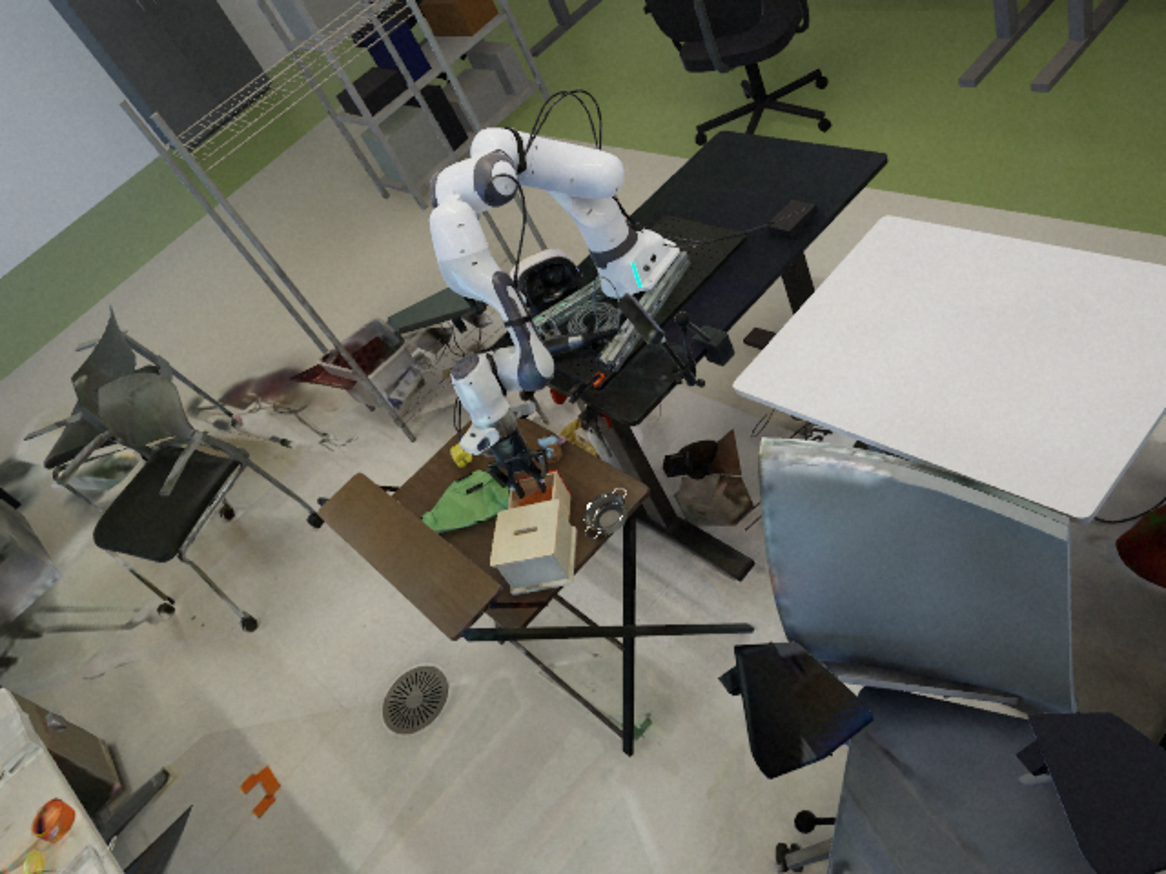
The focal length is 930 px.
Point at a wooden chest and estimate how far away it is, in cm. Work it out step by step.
Position in the image: (534, 567)
Edge pixels: (493, 538), (575, 526)
Size in the image = √((575 - 493)² + (538 - 526)²) = 83 px
True size ≈ 18.9 cm
Depth = focal length · true size / size in the image = 930 · 18.9 / 83 = 211.8 cm
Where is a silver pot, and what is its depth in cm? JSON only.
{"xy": [613, 507], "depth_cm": 211.0}
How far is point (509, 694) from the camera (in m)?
2.75
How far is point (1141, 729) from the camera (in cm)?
203.2
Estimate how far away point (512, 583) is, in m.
2.04
